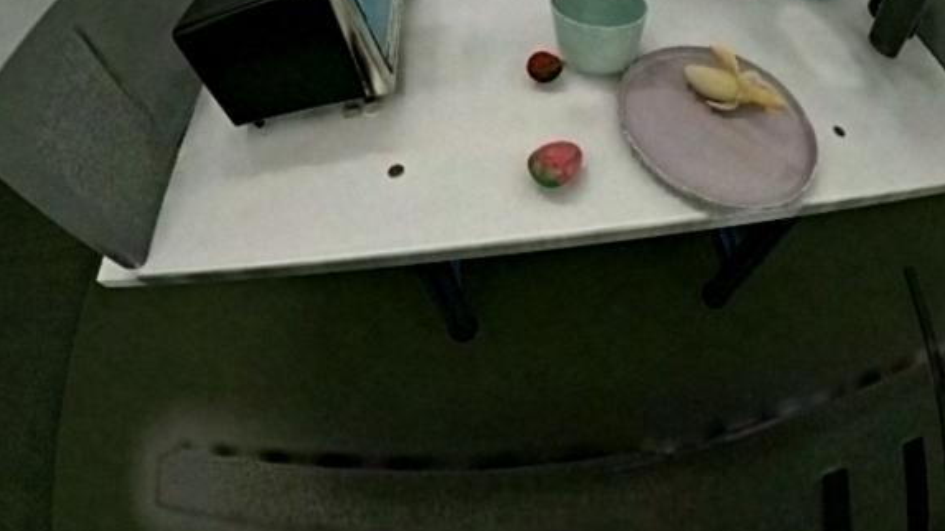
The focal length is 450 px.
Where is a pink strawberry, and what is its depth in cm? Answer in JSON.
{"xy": [541, 167], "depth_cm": 43.8}
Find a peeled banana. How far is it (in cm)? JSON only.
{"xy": [700, 78], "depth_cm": 46.5}
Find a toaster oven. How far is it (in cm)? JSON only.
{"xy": [310, 42], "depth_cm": 47.4}
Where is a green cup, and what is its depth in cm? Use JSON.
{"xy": [619, 14], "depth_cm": 55.0}
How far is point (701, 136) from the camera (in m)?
0.46
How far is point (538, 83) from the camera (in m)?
0.55
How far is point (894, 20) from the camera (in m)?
0.42
